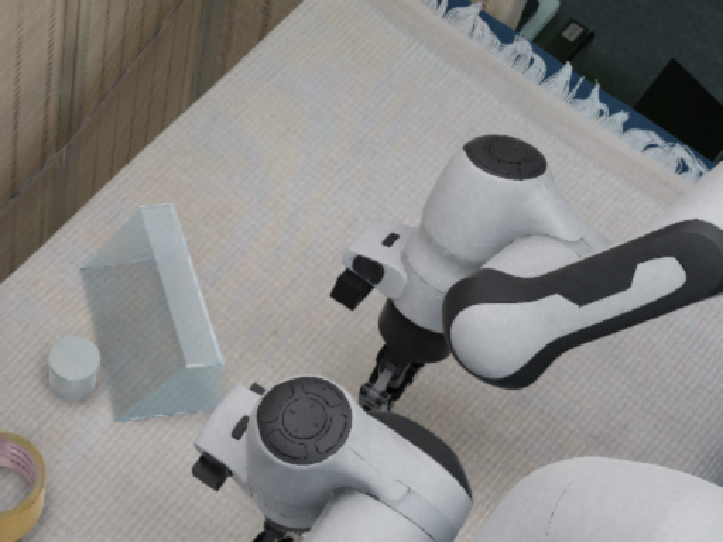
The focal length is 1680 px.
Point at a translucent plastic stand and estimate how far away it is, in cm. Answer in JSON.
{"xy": [181, 352], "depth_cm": 163.0}
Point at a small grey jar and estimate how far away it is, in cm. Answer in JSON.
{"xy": [65, 390], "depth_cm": 167.1}
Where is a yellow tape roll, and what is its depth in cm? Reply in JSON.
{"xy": [34, 467], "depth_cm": 159.2}
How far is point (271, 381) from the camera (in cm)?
174.9
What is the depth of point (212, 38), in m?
2.676
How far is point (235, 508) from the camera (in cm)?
166.1
